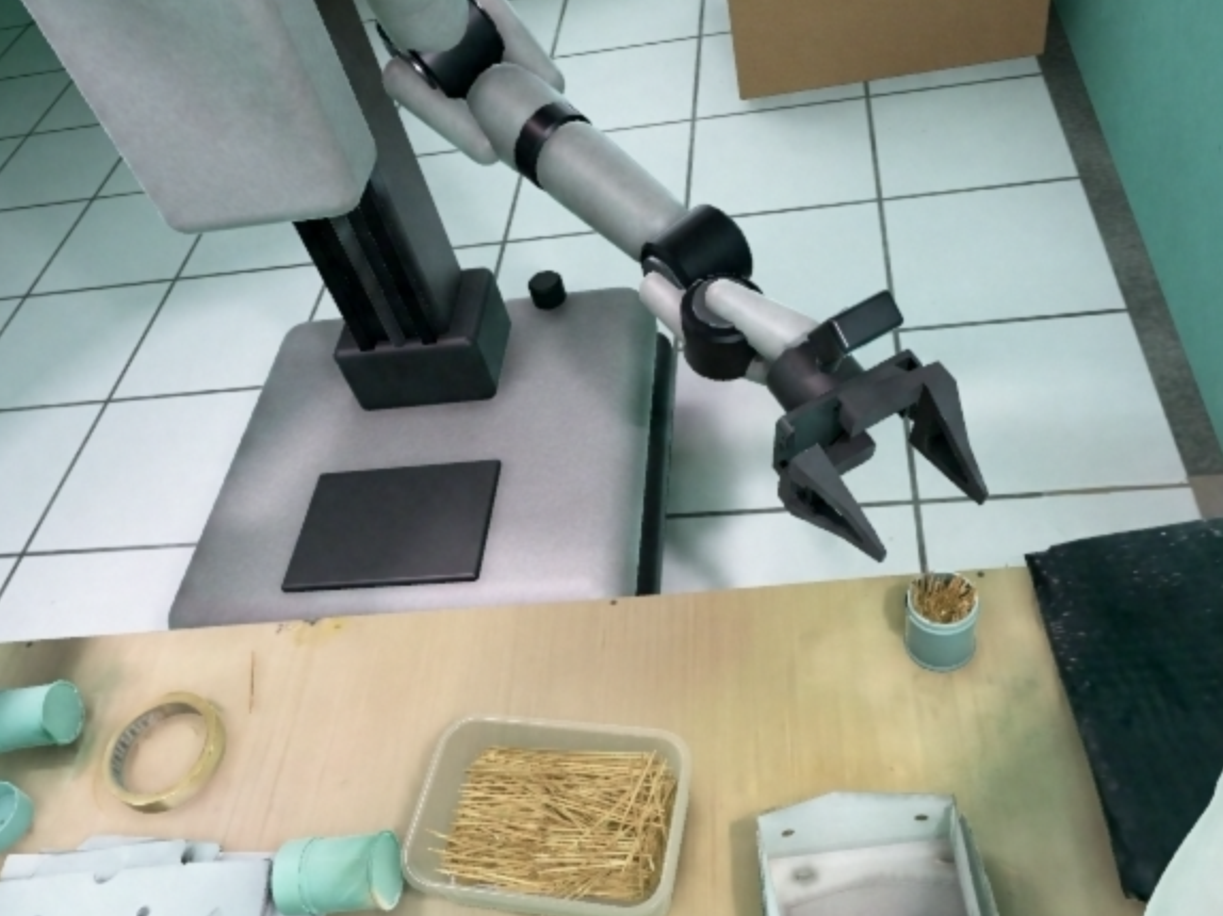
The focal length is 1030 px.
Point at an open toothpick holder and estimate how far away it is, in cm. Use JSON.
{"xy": [944, 648], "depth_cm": 68.7}
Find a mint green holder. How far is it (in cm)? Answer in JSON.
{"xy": [303, 889], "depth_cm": 64.5}
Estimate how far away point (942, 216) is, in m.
1.472
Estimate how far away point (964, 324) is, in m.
1.326
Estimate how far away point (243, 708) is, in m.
0.797
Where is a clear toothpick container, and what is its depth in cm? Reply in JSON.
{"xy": [446, 772], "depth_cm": 68.1}
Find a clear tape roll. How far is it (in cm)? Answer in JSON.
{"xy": [188, 787], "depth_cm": 74.5}
